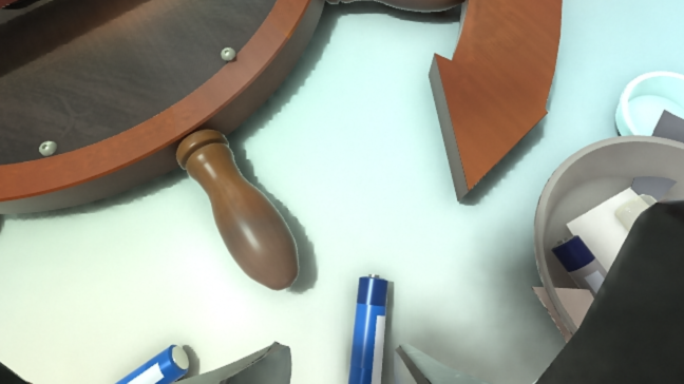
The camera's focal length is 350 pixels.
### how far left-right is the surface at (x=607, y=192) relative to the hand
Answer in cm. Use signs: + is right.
+13.6

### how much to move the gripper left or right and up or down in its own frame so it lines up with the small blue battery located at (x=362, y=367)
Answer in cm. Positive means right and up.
(+0.8, -4.4)

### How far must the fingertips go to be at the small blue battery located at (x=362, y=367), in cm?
5.1

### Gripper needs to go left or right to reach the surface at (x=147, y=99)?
left

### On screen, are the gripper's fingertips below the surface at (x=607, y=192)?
yes

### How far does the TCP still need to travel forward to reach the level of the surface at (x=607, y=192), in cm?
8.3

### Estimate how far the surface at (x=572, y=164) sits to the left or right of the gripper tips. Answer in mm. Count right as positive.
+105

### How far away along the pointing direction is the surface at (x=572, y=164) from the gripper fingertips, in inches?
2.7

